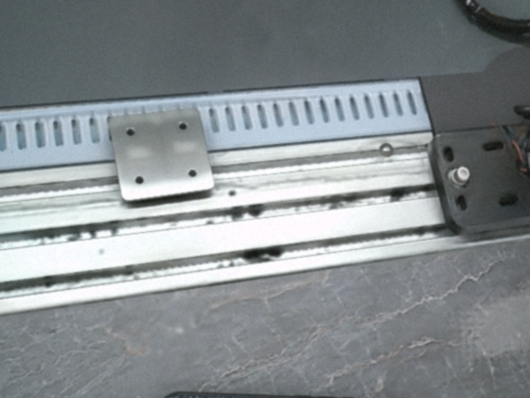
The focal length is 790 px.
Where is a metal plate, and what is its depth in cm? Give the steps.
Location: (158, 150)
Edges: (114, 159), (207, 147)
Apparent size = sqrt((207 - 114)^2 + (159 - 147)^2) = 94 px
Physical size ≈ 5.8 cm
Distance from the camera = focal length * physical size / apparent size = 790 * 5.8 / 94 = 48.7 cm
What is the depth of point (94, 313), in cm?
47.6
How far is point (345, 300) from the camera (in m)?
0.516
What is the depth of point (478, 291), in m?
0.541
